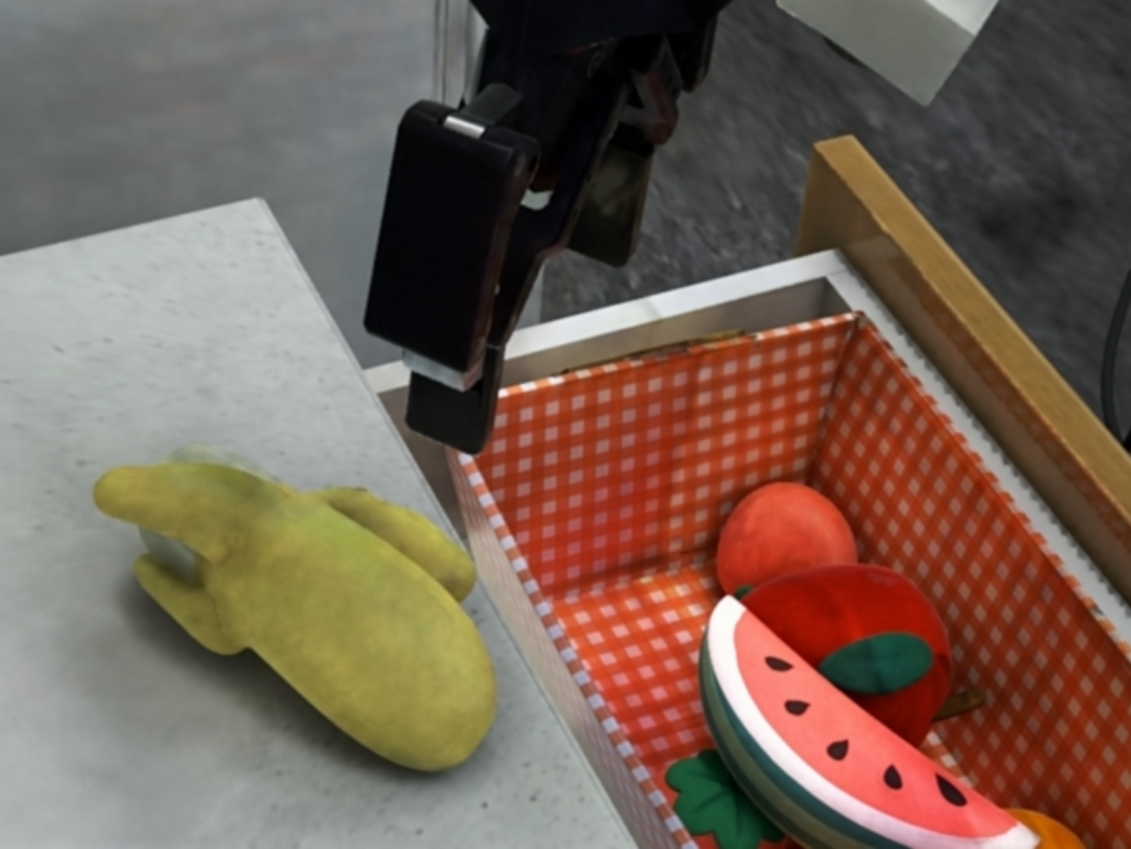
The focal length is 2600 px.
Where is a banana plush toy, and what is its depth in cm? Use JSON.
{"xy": [240, 580], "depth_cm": 73.1}
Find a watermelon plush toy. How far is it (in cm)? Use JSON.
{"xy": [780, 758], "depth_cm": 84.9}
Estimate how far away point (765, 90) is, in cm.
246.6
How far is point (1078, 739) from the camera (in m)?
0.888
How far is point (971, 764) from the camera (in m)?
0.938
